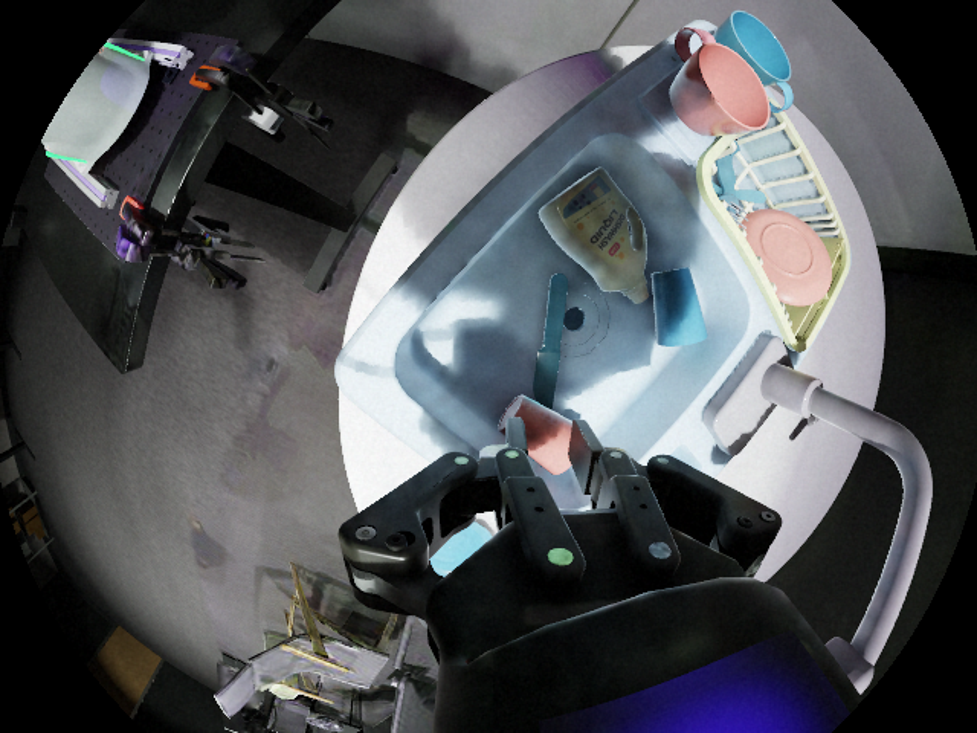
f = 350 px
Quick one: gripper-relative move to the grey toy faucet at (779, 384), all three components? right by 16.4 cm; up by 2.2 cm; forward by 0.8 cm
Identify whether the yellow dish rack at (806, 329) is left or right of the gripper in the image. right
What translation of the gripper, in its own frame, lands the fingertips on the toy soap bottle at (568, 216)? right by 2.1 cm; up by 11.8 cm; forward by 5.7 cm
Please say distance from gripper finger tip until the blue tumbler. 13.5 cm
the toy knife less than 4 cm from the end effector fingertips no
Gripper needs to face the spot at (548, 466). What's the shift across and up/down? right by 1.4 cm; down by 5.0 cm
After going 10 cm forward, am I still short of the yellow dish rack at (806, 329)? no
Homework: in the wrist camera image, how far above or below the gripper axis is the spot at (812, 174)? up by 18.8 cm
